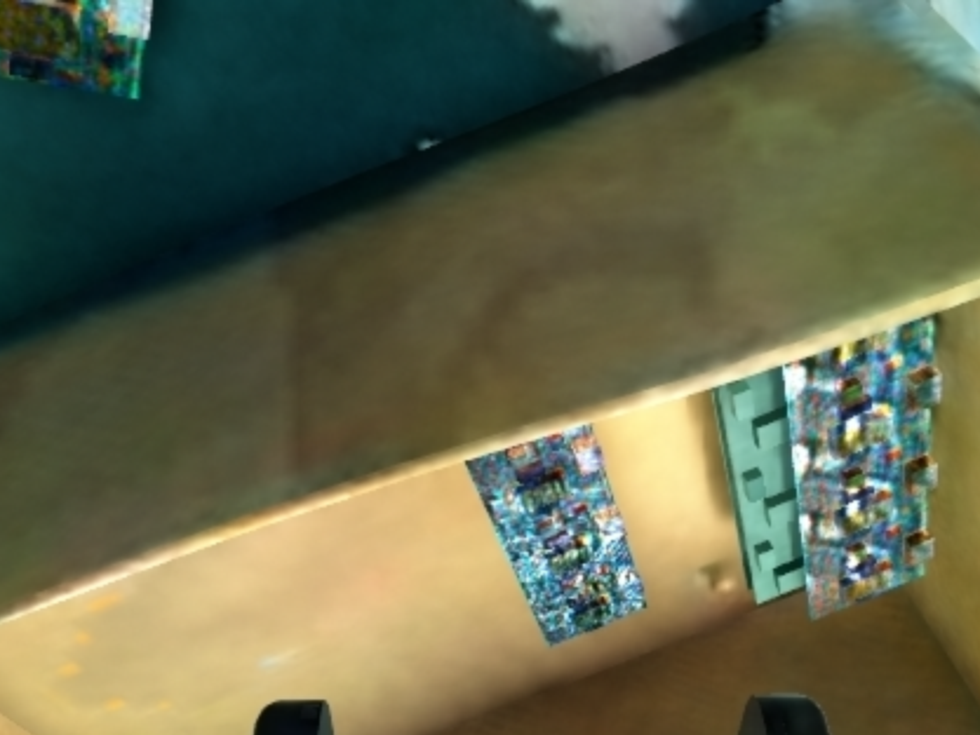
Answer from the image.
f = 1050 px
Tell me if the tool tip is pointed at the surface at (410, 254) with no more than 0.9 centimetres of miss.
no
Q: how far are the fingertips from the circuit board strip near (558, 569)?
16 centimetres
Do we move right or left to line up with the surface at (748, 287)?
right
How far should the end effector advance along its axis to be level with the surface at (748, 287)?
6 centimetres
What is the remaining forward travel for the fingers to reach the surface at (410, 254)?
8 centimetres
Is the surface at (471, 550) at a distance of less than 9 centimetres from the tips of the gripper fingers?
no
